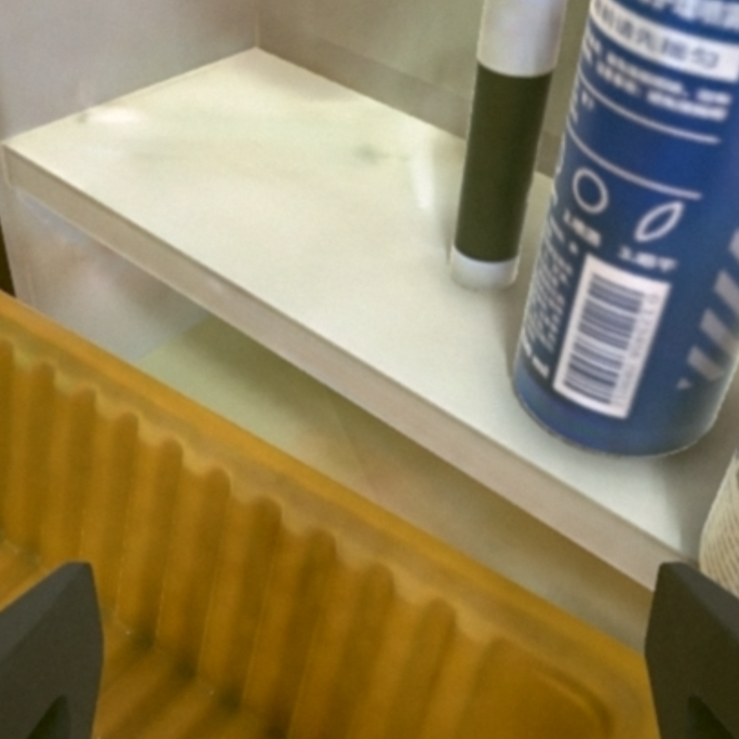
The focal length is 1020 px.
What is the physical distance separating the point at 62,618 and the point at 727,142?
0.112m

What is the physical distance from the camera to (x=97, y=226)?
0.256m

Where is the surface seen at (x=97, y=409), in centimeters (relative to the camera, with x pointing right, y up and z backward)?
(-6.6, -1.0, -24.5)

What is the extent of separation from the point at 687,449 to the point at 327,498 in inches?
2.96

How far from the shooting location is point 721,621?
0.319 ft

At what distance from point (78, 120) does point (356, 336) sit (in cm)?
11.9

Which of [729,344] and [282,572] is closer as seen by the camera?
[729,344]

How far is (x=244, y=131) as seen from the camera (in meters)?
0.284

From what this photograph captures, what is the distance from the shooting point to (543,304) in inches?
7.32

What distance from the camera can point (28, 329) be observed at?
25.7 centimetres

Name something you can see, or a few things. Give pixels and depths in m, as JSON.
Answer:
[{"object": "lip balm stick", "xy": [500, 146], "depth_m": 0.208}]

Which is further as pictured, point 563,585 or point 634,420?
point 563,585

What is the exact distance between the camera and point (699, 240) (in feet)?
0.524

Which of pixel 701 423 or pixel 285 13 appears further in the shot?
pixel 285 13

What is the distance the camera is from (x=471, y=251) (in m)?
0.227

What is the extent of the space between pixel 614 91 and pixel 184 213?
0.414 ft

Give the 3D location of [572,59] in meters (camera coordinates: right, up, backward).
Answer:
(0.051, 0.078, -0.255)

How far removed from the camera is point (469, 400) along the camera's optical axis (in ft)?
0.671
